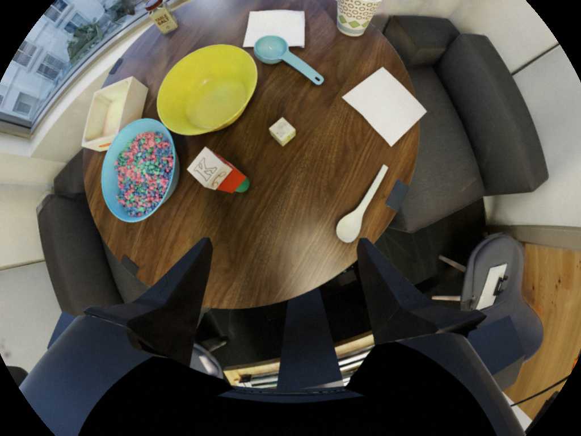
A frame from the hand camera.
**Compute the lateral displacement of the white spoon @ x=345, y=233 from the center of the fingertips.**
Right by 9.0 cm

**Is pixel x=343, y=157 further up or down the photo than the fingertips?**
Up

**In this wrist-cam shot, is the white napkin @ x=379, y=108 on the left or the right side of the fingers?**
Right

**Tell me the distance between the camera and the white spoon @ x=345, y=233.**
34.0 cm

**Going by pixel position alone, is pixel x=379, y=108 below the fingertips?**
No

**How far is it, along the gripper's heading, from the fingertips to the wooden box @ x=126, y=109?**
27.6 cm

